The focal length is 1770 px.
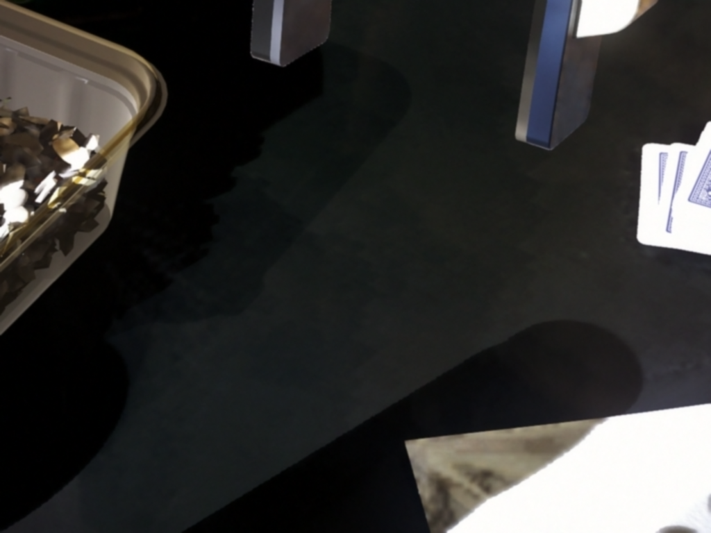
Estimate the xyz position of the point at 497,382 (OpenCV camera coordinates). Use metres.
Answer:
(0.053, 0.043, 0.661)

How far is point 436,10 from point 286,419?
264mm

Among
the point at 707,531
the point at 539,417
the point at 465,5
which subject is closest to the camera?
the point at 707,531

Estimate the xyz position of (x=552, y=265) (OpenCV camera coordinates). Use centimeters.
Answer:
(7.9, 0.0, 70.8)

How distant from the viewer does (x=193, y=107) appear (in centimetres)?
77.6

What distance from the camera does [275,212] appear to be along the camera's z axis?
727 mm

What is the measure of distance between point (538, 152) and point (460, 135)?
3.5cm

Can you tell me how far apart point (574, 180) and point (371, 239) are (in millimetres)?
94

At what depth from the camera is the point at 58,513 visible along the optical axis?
61.3 centimetres

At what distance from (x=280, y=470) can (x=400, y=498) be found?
0.145 ft

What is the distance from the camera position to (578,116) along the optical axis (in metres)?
0.357

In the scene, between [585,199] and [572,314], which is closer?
[572,314]

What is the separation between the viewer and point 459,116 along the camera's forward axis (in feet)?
2.543

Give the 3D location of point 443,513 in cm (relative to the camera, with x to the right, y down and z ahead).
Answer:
(3.0, 8.6, 61.4)

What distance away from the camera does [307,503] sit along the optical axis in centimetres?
61.8

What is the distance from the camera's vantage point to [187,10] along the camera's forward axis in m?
0.828

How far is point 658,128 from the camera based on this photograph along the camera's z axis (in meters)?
0.772

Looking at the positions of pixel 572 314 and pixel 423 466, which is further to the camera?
pixel 572 314

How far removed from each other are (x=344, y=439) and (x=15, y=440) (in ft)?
0.388

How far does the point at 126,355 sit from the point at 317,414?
78 mm

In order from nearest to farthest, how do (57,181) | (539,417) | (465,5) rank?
(539,417) → (57,181) → (465,5)

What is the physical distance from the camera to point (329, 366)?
0.665 m
